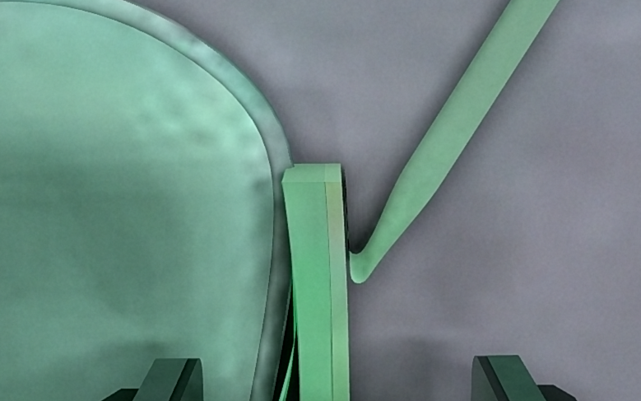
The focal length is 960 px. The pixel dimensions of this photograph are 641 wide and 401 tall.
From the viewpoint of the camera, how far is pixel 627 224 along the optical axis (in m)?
0.172

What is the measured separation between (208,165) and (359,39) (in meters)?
0.034

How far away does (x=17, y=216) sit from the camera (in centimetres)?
16.8

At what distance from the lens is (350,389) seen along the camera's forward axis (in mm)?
179

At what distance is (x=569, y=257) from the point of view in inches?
6.84

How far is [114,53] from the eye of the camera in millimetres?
163

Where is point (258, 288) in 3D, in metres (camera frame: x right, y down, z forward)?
(-0.011, 0.016, 0.170)

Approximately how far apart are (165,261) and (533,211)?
66 mm

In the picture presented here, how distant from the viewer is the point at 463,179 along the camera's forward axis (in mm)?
171

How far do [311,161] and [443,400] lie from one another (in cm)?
5.1

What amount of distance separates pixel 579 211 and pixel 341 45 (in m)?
0.052

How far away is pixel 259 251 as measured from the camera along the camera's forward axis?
0.169 m

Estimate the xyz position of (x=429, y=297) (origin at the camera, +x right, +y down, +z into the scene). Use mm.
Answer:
(20, 18, 175)

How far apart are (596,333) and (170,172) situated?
0.083 m

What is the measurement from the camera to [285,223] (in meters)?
0.167

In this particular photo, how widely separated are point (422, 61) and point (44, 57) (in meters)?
0.065

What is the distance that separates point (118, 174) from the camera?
167mm

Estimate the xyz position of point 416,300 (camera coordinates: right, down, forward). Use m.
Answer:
(0.018, 0.018, 0.176)
